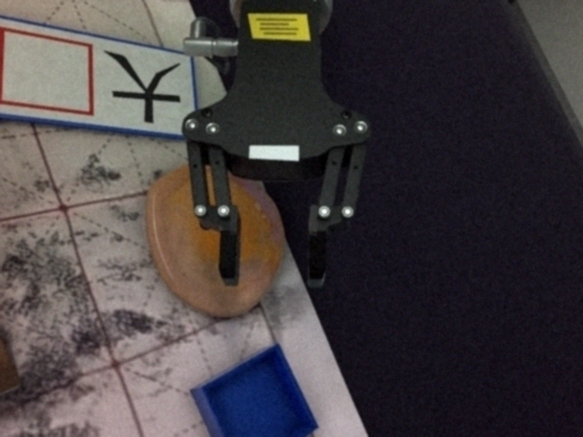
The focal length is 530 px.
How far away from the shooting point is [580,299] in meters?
0.544

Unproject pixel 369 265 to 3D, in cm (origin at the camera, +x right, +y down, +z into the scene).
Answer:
(6.3, 3.8, 42.5)

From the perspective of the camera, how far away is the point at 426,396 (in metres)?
0.410

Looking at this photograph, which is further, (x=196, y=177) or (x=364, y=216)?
(x=364, y=216)

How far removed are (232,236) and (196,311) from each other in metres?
0.125

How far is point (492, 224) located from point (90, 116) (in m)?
0.377

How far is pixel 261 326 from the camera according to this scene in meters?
0.360

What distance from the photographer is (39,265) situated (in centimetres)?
30.5

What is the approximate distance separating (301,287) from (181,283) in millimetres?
95

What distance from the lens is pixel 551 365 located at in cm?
49.1

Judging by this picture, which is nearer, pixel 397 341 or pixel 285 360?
pixel 285 360

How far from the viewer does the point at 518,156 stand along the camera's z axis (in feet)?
1.883

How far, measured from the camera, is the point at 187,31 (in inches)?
16.17

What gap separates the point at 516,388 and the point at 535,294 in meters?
0.100

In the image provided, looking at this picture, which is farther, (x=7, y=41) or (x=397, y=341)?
(x=397, y=341)

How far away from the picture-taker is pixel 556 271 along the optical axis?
540 millimetres

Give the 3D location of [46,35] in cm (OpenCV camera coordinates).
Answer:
(-16.2, -12.1, 34.8)
